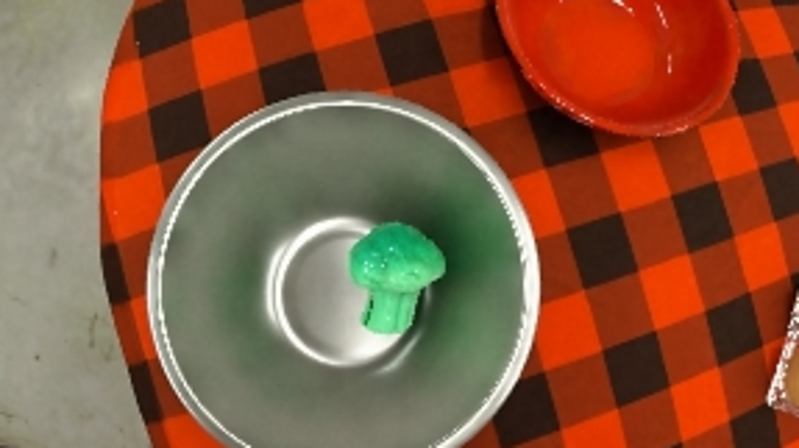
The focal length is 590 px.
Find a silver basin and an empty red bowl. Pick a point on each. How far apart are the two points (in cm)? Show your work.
Silver basin: pixel (329, 385), depth: about 34.5 cm
Empty red bowl: pixel (622, 51), depth: about 37.0 cm
Difference across the image: about 29.3 cm
Depth difference = 37.0 - 34.5 = 2.5 cm
Straight-line distance = sqrt(difference across the image^2 + depth difference^2) = sqrt(29.3^2 + 2.5^2) = 29.4 cm
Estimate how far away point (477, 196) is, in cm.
30.2
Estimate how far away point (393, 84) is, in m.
0.366
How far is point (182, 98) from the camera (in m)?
0.362
